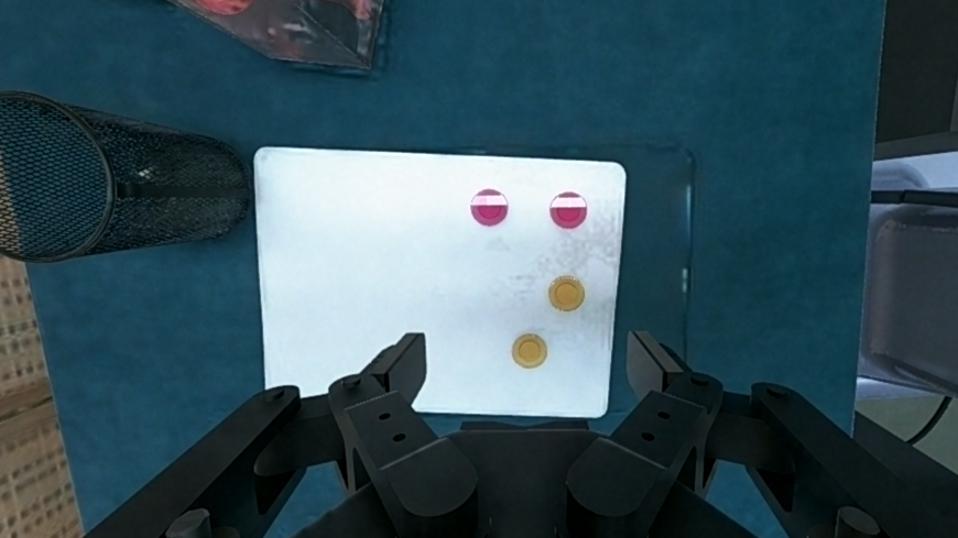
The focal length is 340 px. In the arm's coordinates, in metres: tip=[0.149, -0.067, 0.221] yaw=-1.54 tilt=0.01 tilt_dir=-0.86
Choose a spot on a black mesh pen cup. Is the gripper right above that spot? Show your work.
Black mesh pen cup: pixel (208, 190)
Going straight down, the gripper lands at: (527, 279)
Gap right in the picture ≈ -0.219 m
Gap up in the picture ≈ 0.073 m
Picture right, in the arm's axes = (cos(yaw), sin(yaw)) = (cos(-1.54), sin(-1.54)) = (0.031, -1.000)
Picture up, in the arm's axes = (-sin(yaw), cos(yaw)) = (1.000, 0.031)
Move = gap right × picture right + gap up × picture up = -0.219 × (0.031, -1.000) + 0.073 × (1.000, 0.031) = (0.066, 0.221) m
Goal = tip + move = (0.149, -0.067) + (0.066, 0.221) = (0.215, 0.154) m
Length of the move = √(0.066² + 0.221²) = 0.231 m
Lined up (within 0.02 m)? 0.231 ≥ 0.02, so no
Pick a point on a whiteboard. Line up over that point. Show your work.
Whiteboard: pixel (361, 234)
Going straight down, the gripper lands at: (527, 279)
Gap right in the picture ≈ -0.135 m
Gap up in the picture ≈ 0.038 m
Picture right, in the arm's axes = (cos(yaw), sin(yaw)) = (cos(-1.54), sin(-1.54)) = (0.031, -1.000)
Picture up, in the arm's axes = (-sin(yaw), cos(yaw)) = (1.000, 0.031)
Move = gap right × picture right + gap up × picture up = -0.135 × (0.031, -1.000) + 0.038 × (1.000, 0.031) = (0.034, 0.136) m
Goal = tip + move = (0.149, -0.067) + (0.034, 0.136) = (0.183, 0.069) m
Length of the move = √(0.034² + 0.136²) = 0.140 m
Lined up already (within 0.02 m)? 0.140 ≥ 0.02, so no
